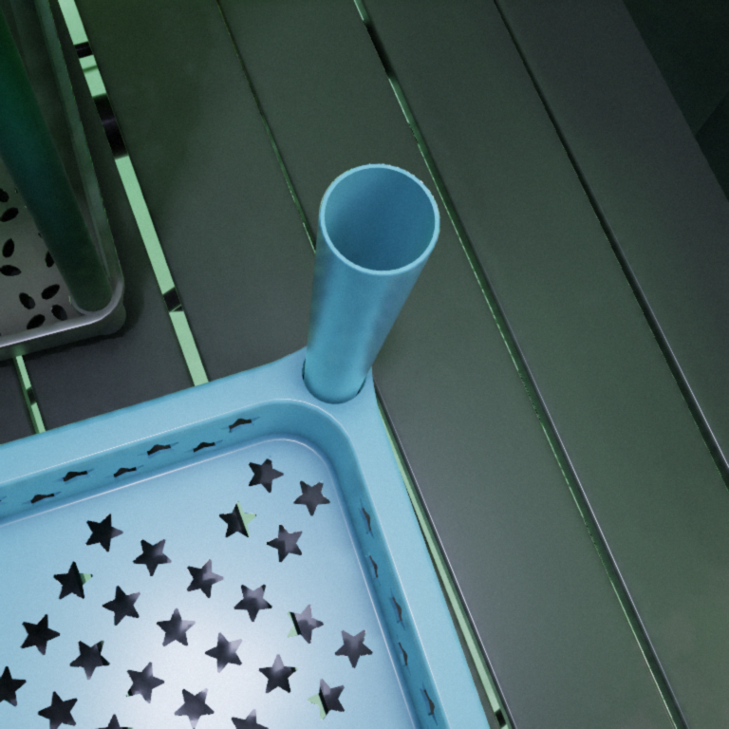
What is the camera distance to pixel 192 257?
0.34m

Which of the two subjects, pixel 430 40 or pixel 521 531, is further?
pixel 430 40

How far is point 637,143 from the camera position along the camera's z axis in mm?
376

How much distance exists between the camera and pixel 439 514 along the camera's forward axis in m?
0.33

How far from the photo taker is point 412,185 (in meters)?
0.16

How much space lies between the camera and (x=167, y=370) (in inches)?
12.98

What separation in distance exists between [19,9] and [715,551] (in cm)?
34.6

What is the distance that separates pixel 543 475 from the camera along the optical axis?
0.34 metres

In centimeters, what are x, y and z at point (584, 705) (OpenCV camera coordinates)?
(7.9, 12.3, 31.5)

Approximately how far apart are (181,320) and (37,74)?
498 millimetres

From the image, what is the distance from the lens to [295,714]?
0.894 ft

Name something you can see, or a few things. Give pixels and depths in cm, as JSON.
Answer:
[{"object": "empty light blue tray", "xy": [342, 540], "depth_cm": 28.7}, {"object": "long blue tube", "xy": [359, 233], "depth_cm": 18.6}]

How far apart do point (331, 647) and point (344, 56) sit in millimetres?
240

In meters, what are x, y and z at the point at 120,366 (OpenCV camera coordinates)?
(-0.092, 0.001, 0.328)

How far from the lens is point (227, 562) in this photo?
0.28 meters

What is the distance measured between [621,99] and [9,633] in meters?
0.32

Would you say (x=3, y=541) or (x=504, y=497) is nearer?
(x=3, y=541)
